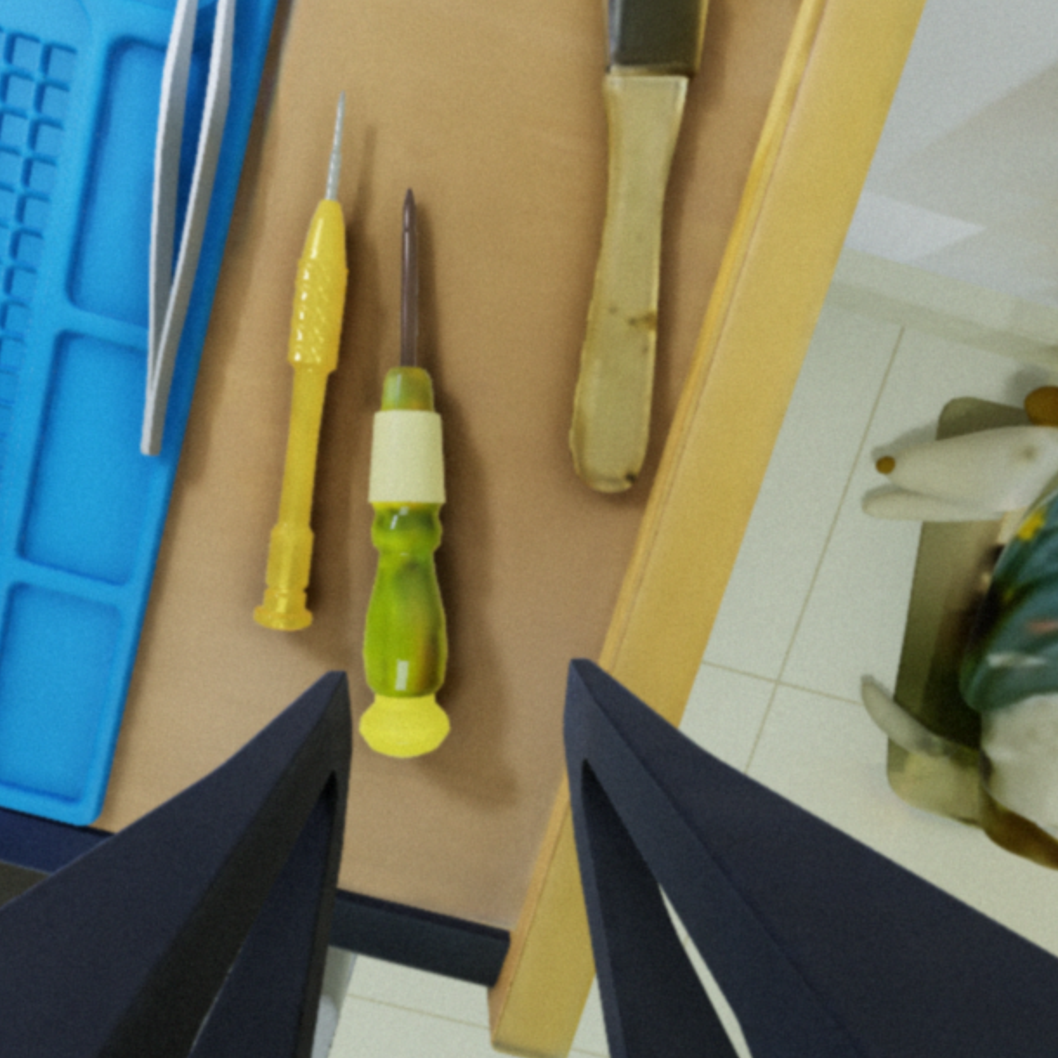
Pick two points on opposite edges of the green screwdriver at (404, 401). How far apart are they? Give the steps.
Actual size: about 12.1 cm
Edges: (404, 198), (404, 757)
Size in pixels = 757 - 198 = 559 px
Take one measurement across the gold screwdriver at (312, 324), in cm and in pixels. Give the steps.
Actual size: about 10.3 cm
Edges: (281, 629), (330, 154)
Size in pixels = sqrt((330 - 281)^2 + (629 - 154)^2) = 478 px
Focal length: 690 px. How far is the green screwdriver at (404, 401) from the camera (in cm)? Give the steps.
Depth = focal length * actual size / size in pixels = 690 * 12.1 / 559 = 14.9 cm
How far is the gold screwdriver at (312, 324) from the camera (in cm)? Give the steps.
Depth = focal length * actual size / size in pixels = 690 * 10.3 / 478 = 14.9 cm
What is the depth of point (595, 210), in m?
0.15
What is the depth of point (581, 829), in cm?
9.2
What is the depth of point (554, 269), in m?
0.15
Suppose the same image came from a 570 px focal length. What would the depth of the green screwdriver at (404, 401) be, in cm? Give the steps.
Depth = focal length * actual size / size in pixels = 570 * 12.1 / 559 = 12.3 cm
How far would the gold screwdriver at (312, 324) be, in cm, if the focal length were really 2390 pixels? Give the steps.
Depth = focal length * actual size / size in pixels = 2390 * 10.3 / 478 = 51.5 cm
